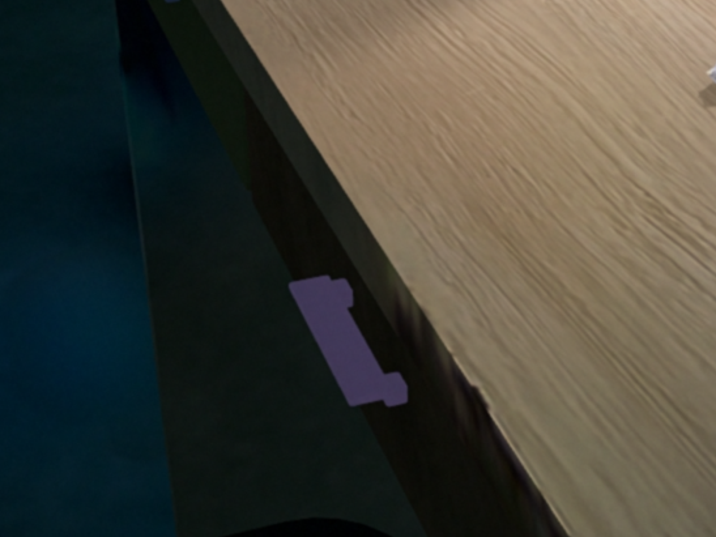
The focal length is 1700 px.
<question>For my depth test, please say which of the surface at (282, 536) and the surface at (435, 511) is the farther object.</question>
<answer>the surface at (282, 536)</answer>
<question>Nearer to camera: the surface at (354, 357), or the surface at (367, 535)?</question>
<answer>the surface at (354, 357)</answer>
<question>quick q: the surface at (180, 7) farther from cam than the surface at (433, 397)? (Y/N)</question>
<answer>Y</answer>
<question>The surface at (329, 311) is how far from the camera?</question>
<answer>0.630 meters</answer>
